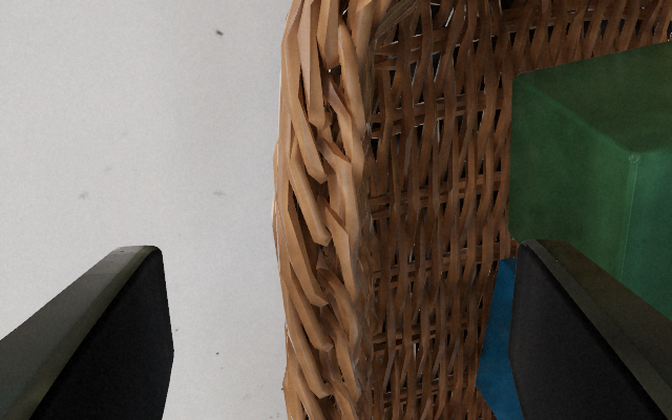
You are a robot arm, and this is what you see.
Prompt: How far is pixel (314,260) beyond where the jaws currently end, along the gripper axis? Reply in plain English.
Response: The along-axis distance from the fingertips to pixel (314,260) works out to 1.3 inches.

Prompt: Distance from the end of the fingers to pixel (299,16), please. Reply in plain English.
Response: The gap from the gripper tips to pixel (299,16) is around 1.8 inches.

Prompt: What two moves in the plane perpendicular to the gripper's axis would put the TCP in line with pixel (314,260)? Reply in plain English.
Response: The sideways and vertical offset from the gripper's axis to pixel (314,260) is 0.2 inches left and 0.6 inches down.

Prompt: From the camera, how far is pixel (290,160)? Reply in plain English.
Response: The depth at pixel (290,160) is 4.7 inches.

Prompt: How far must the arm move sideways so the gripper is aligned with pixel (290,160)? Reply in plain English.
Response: Centering the tool tip on pixel (290,160) calls for a sideways translation of 0.3 inches left.

